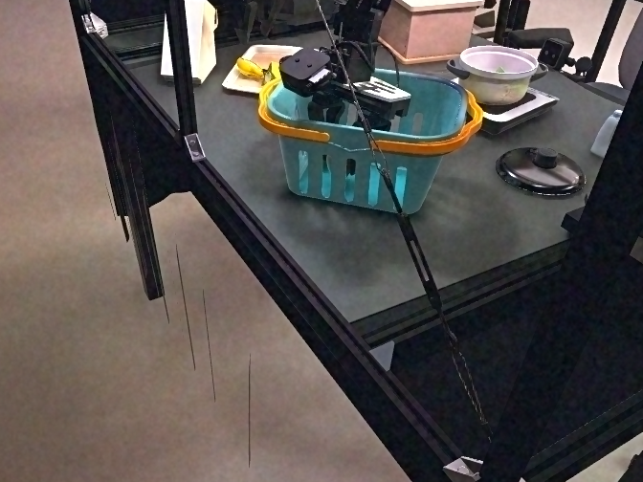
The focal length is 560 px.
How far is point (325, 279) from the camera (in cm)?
63.9
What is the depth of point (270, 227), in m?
0.71
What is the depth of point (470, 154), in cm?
84.7
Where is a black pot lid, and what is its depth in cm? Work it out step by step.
Pixel: (534, 163)
Endpoints: (496, 171), (583, 171)
Apparent size = 583 − 496 = 87 px
Physical size ≈ 11.5 cm
Distance = focal length × physical size / apparent size = 560 × 11.5 / 87 = 74.0 cm
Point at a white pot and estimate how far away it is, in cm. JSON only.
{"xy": [484, 67], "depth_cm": 94.7}
